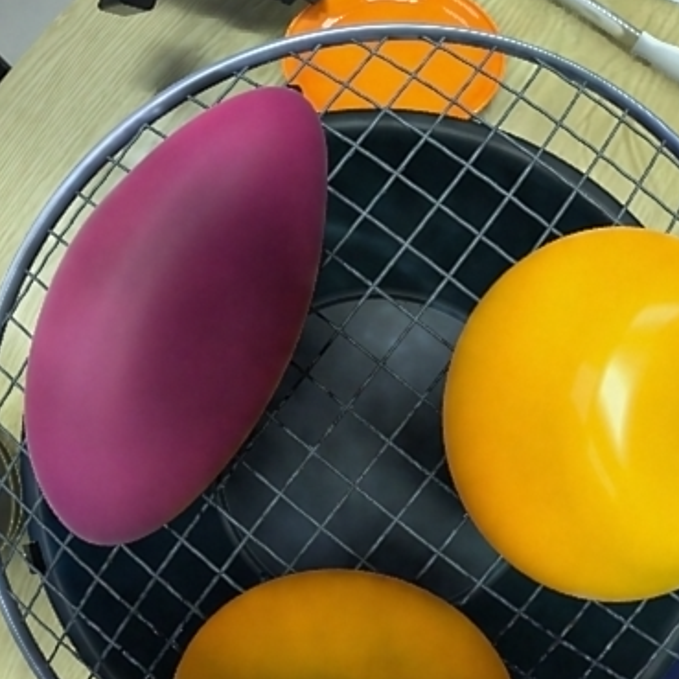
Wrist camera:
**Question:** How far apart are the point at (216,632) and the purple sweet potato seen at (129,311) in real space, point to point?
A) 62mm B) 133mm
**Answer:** A

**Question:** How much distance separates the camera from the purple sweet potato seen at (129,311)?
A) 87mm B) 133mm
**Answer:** A

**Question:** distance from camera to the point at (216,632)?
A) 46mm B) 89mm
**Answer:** B

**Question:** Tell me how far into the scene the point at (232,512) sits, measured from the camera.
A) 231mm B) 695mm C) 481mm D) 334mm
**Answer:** A

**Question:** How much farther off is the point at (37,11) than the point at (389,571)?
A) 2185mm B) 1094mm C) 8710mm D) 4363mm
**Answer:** B

